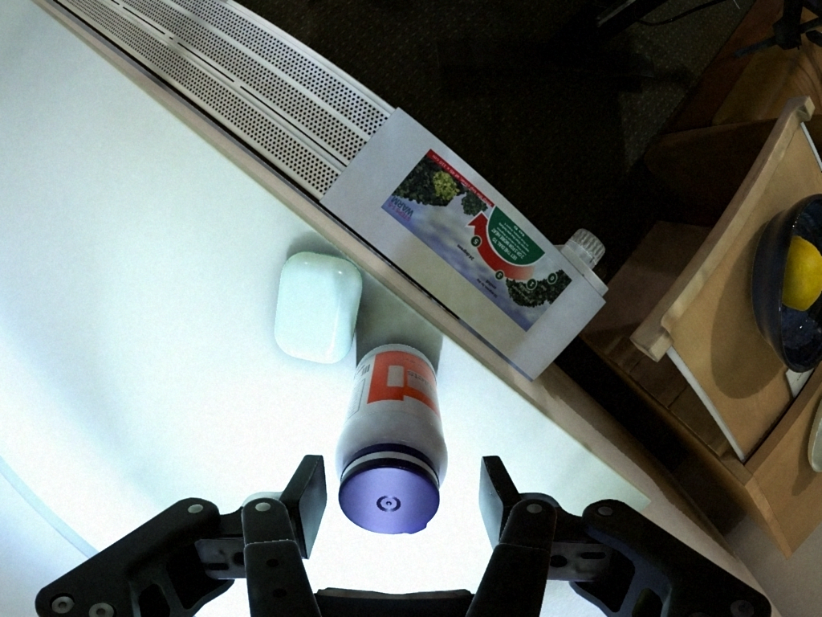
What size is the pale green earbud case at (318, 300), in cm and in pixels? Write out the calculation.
Real size ≈ 5.8 cm
Endpoints: (307, 359), (327, 253)
Size in the image = √((327 - 307)² + (359 - 253)²) = 108 px
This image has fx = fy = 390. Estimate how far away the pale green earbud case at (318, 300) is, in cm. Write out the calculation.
Depth = focal length × real size / size in the image = 390 × 5.8 / 108 = 20.9 cm
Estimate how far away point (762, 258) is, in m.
0.264
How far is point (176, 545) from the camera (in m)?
0.067
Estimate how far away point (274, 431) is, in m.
0.243
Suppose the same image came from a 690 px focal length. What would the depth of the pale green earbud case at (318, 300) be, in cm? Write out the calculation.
Depth = focal length × real size / size in the image = 690 × 5.8 / 108 = 37.1 cm
